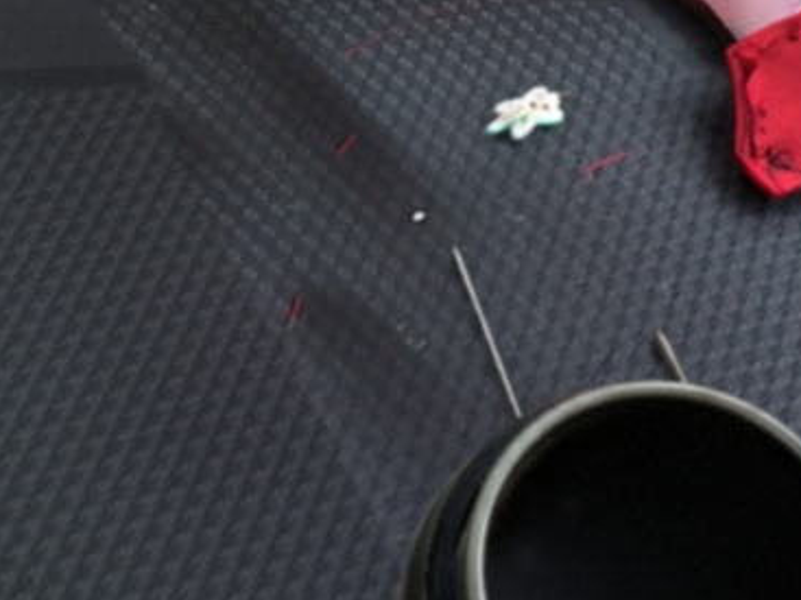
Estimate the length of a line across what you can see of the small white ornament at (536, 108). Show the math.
Real size: about 2.4 cm
Edges: (484, 132), (571, 94)
Apparent size = sqrt((571 - 484)^2 + (132 - 94)^2) = 95 px
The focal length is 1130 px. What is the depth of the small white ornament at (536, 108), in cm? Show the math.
Depth = focal length * real size / apparent size = 1130 * 2.4 / 95 = 28.5 cm
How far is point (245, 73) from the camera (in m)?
0.267
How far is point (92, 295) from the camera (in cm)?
24.3
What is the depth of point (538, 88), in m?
0.267
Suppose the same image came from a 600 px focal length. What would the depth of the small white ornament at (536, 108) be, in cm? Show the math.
Depth = focal length * real size / apparent size = 600 * 2.4 / 95 = 15.2 cm
